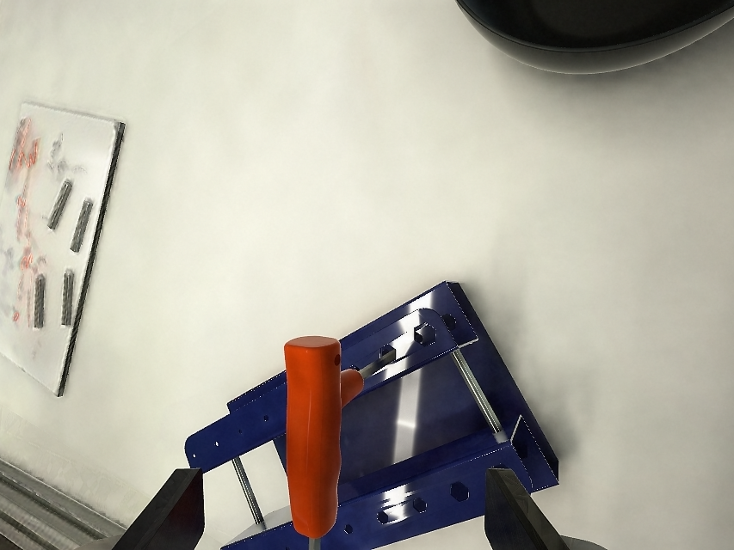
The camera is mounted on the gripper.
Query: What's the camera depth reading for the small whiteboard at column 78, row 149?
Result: 0.443 metres
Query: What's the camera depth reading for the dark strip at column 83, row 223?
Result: 0.427 metres
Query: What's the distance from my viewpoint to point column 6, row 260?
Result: 0.495 metres
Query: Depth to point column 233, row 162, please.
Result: 0.359 metres
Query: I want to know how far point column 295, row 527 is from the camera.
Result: 0.152 metres
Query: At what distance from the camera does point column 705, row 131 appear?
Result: 0.226 metres
